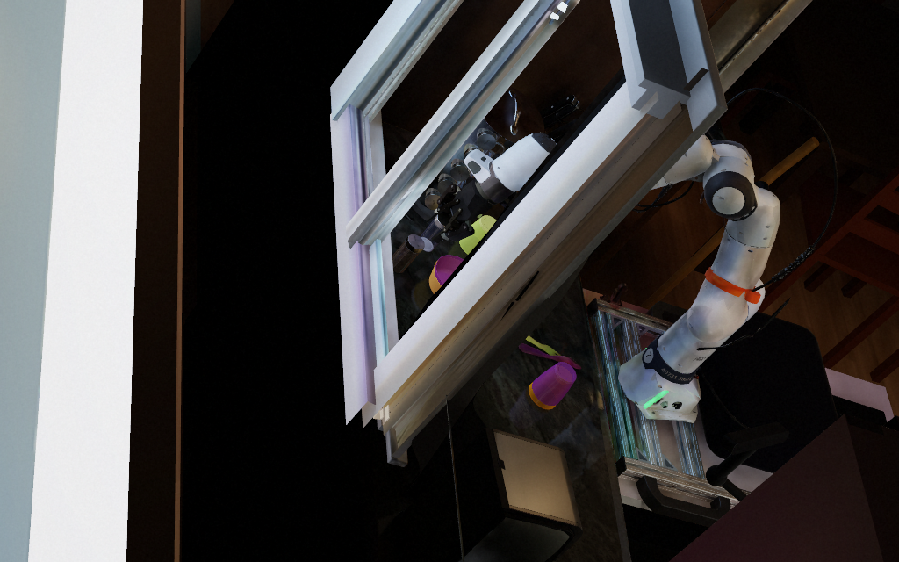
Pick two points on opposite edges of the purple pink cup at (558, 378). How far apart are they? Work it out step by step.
Real size ≈ 10.4 cm
Edge pixels: (538, 399), (571, 366)
Apparent size = √((571 - 538)² + (399 - 366)²) = 47 px
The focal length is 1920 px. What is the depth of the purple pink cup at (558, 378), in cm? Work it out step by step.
Depth = focal length · real size / apparent size = 1920 · 10.4 / 47 = 424.9 cm
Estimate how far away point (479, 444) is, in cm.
364.5
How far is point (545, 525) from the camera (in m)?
3.596
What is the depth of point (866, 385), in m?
5.145
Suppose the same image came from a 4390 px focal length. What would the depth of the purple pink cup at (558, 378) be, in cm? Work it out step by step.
Depth = focal length · real size / apparent size = 4390 · 10.4 / 47 = 971.4 cm
